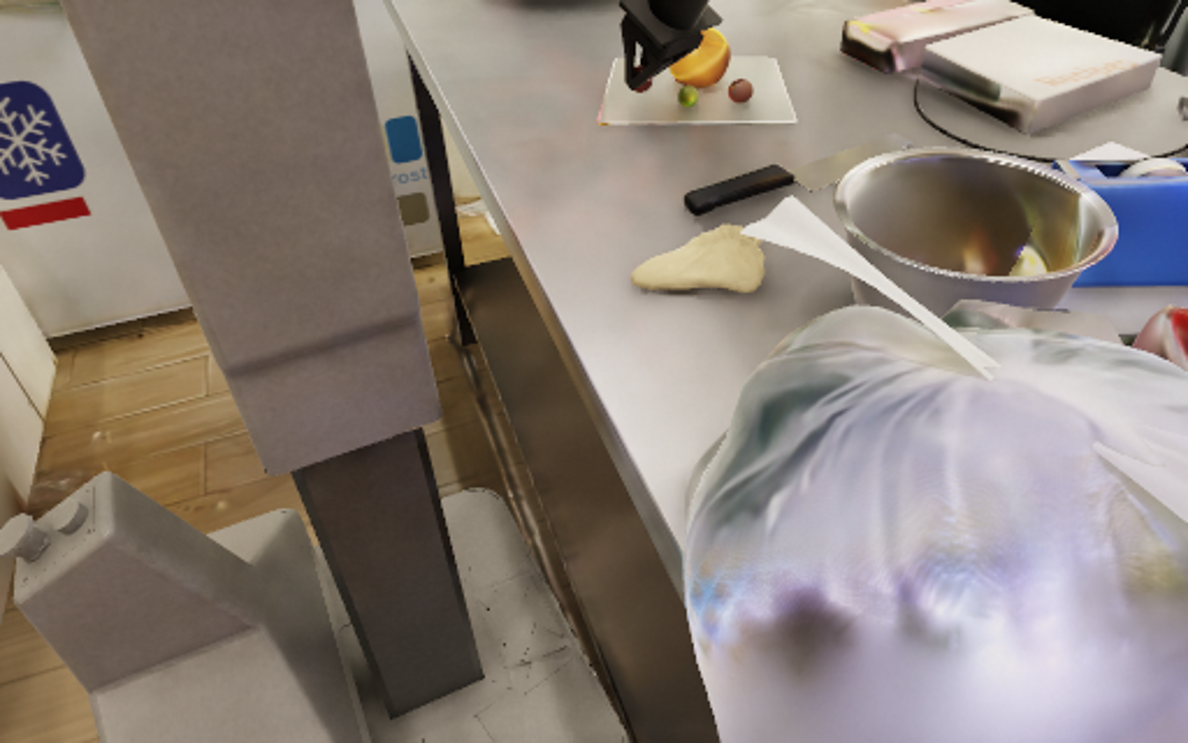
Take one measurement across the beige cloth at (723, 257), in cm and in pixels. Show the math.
Real size: about 9.1 cm
Opposite edges: (657, 256), (765, 259)
Size in the image = sqrt((765 - 657)^2 + (259 - 256)^2) = 108 px
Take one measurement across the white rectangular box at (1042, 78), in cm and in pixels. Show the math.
Real size: about 21.0 cm
Opposite edges: (930, 44), (1118, 102)
Size in the image = sqrt((1118 - 930)^2 + (102 - 44)^2) = 197 px
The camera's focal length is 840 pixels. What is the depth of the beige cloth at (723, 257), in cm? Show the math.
Distance from the camera = focal length * real size / size in the image = 840 * 9.1 / 108 = 70.8 cm
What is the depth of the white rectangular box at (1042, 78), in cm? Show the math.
Distance from the camera = focal length * real size / size in the image = 840 * 21.0 / 197 = 89.5 cm
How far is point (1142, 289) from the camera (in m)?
0.669
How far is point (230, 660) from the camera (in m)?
0.841
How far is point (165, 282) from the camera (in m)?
2.004
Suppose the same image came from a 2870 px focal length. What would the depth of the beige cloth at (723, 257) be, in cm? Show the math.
Distance from the camera = focal length * real size / size in the image = 2870 * 9.1 / 108 = 241.8 cm
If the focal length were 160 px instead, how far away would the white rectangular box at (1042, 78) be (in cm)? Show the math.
Distance from the camera = focal length * real size / size in the image = 160 * 21.0 / 197 = 17.1 cm
